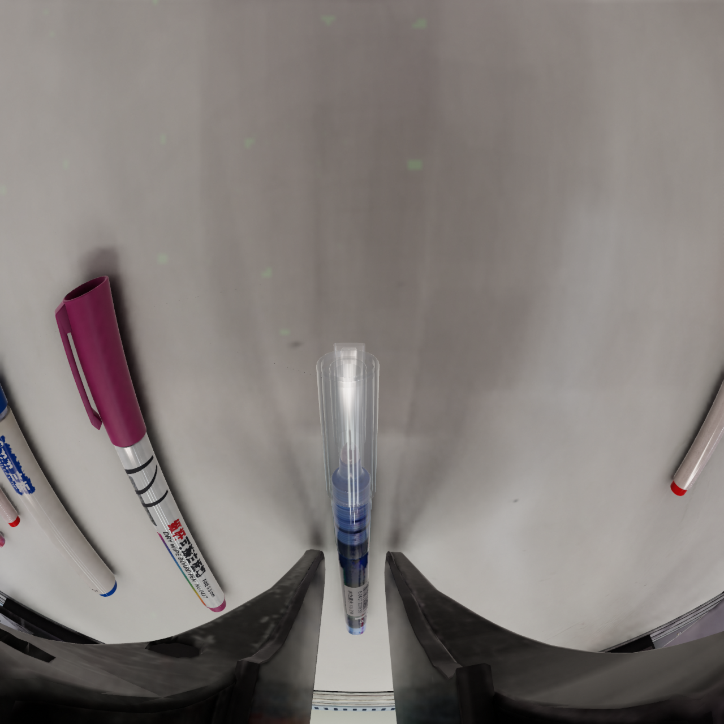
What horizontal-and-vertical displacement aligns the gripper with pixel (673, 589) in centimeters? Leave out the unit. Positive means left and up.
[-25.7, -14.6]

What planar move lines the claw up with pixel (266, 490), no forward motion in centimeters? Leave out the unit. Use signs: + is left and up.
[+2.6, +2.2]

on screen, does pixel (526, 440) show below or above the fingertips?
above

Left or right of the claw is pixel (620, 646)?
right

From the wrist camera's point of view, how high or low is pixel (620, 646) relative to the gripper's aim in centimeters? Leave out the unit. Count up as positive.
-30.3

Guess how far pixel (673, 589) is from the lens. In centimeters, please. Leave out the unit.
17.9

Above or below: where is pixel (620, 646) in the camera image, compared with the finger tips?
below

